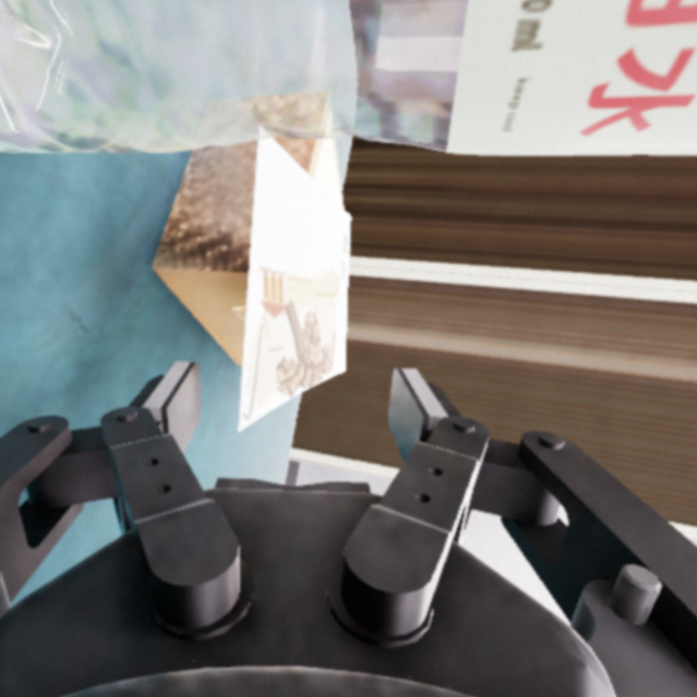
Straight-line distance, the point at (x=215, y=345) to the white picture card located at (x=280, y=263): 104 millimetres.
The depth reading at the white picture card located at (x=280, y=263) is 159 millimetres.
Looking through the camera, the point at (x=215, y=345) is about 245 millimetres away.
